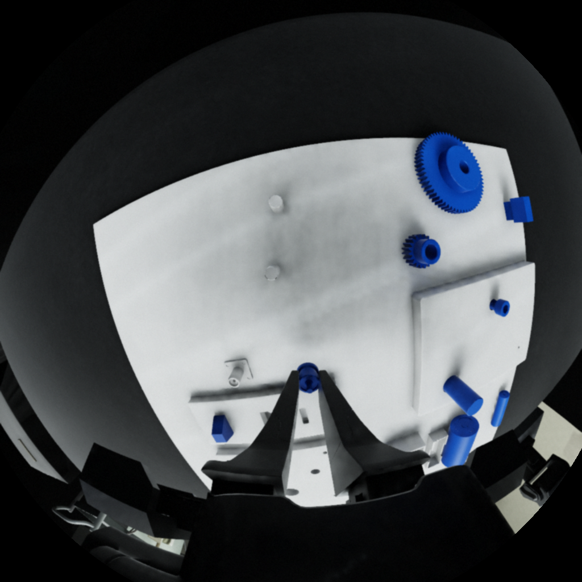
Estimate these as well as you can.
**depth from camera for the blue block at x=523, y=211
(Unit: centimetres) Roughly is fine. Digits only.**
11

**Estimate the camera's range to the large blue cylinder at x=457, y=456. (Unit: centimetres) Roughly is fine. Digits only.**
14

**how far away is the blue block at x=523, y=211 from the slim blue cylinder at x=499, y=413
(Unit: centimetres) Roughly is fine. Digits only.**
22

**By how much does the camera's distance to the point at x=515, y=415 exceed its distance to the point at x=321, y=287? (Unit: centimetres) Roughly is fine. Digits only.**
4

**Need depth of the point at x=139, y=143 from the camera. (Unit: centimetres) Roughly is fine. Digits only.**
13

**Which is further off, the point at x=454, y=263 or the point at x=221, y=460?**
point at x=221, y=460

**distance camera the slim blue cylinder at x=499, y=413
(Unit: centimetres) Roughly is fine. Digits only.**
16

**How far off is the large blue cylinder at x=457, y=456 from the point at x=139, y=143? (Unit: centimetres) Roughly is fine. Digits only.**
41

